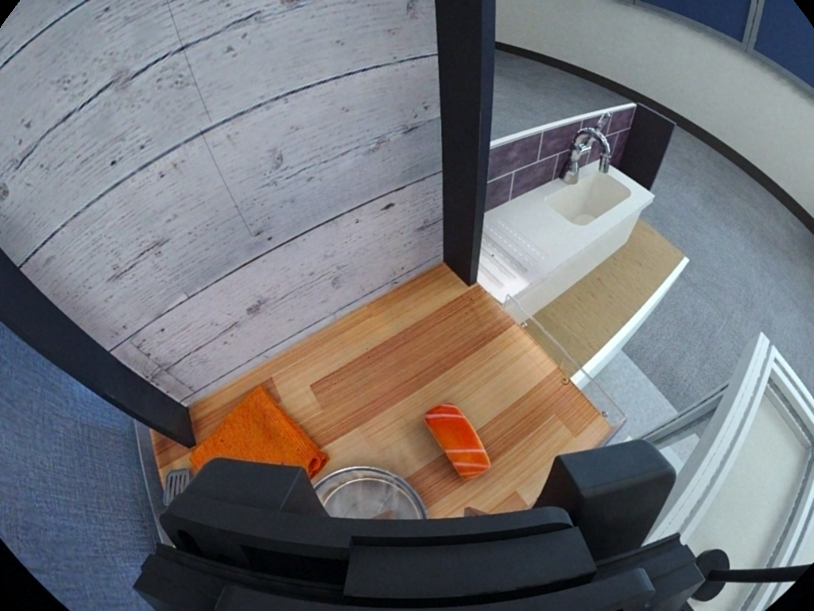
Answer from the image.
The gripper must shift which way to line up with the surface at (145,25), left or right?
Left.
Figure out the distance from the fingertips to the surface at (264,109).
0.237m.
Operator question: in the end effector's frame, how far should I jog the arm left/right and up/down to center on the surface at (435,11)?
Right by 0.006m, then up by 0.280m.
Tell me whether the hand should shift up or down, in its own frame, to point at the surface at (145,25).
Up.
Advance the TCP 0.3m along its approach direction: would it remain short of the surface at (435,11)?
No.
